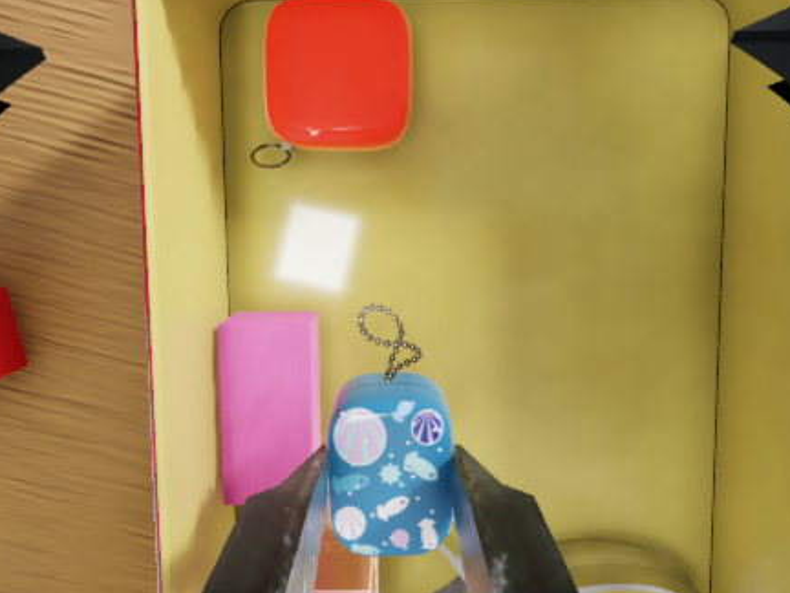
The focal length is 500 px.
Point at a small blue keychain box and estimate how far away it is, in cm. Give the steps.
Pixel: (384, 460)
Edge pixels: (325, 430), (453, 430)
Apparent size = 453 − 325 = 128 px
Physical size ≈ 3.0 cm
Depth = focal length × physical size ÷ apparent size = 500 × 3.0 ÷ 128 = 11.7 cm
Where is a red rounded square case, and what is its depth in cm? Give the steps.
Pixel: (324, 94)
Edge pixels: (263, 82), (411, 82)
Apparent size = 411 − 263 = 148 px
Physical size ≈ 4.5 cm
Depth = focal length × physical size ÷ apparent size = 500 × 4.5 ÷ 148 = 15.2 cm
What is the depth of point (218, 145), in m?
0.171
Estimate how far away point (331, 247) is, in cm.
17.7
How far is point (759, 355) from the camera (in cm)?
15.8
